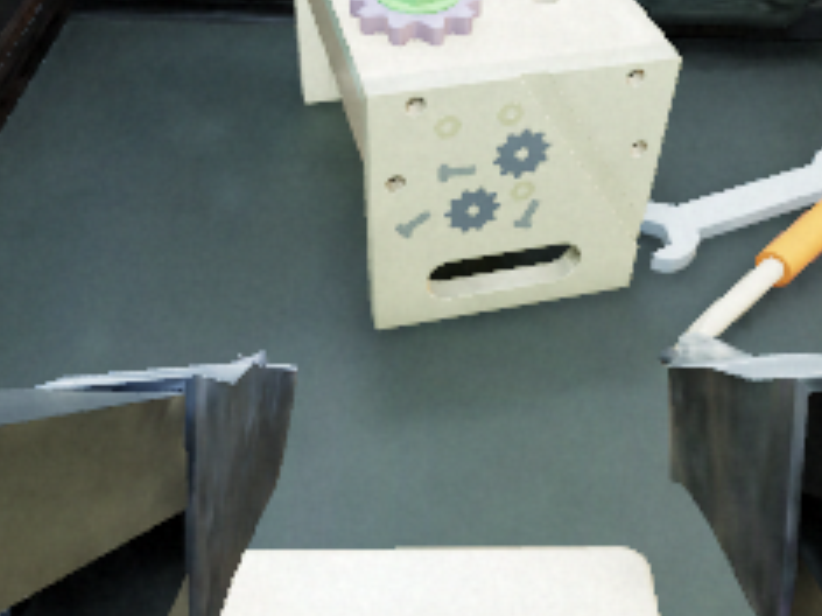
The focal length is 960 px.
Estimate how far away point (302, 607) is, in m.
0.230
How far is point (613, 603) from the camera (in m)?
0.233
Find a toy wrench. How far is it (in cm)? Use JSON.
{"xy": [802, 190], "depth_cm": 51.1}
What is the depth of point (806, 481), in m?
0.076
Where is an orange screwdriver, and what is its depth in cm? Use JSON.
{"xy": [802, 232], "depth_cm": 47.1}
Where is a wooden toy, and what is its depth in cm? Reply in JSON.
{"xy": [582, 148], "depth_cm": 40.0}
